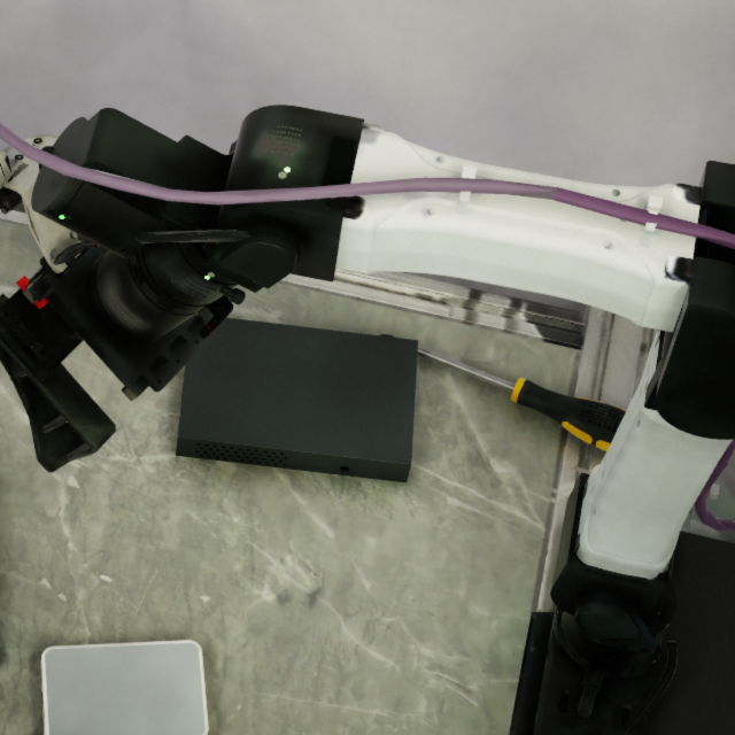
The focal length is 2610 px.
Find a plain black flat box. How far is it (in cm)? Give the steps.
Pixel: (246, 419)
Opposite edges: (182, 384), (414, 411)
Apparent span = sqrt((414 - 182)**2 + (411 - 384)**2) = 234 px
True span ~ 15.9 cm
Depth = focal length * true span / apparent span = 2610 * 15.9 / 234 = 177.3 cm
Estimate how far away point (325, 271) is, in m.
1.365
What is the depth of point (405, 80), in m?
1.744
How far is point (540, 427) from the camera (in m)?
1.812
